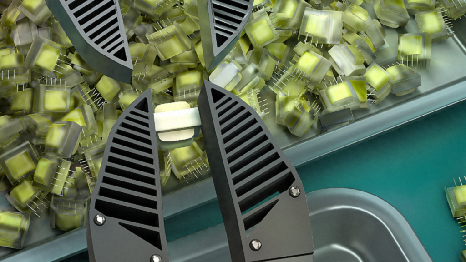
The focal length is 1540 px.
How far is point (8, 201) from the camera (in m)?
0.777
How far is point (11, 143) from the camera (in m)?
0.776
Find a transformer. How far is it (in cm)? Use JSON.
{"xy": [183, 128], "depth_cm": 51.6}
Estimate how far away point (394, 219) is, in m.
0.762
